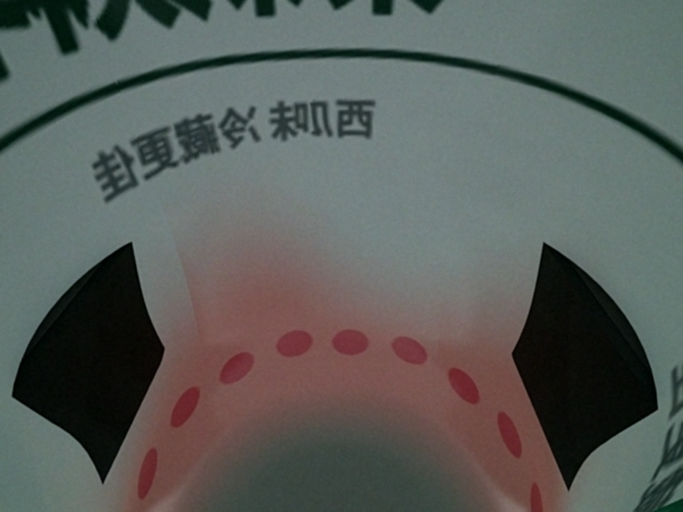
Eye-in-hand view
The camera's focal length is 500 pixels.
Measured in 3D, the distance from the point at (464, 237) to the point at (472, 343) is 2.2 centimeters.
Between the point at (125, 276) and the point at (455, 349), the distance is 6.0 centimeters.
Comparing the point at (471, 18) with the point at (455, 349), the object at greater depth is the point at (455, 349).
Looking through the camera, the point at (472, 343) is about 9.0 centimeters away.
Relative to the camera, the point at (371, 3) sits at a depth of 6.7 centimeters.
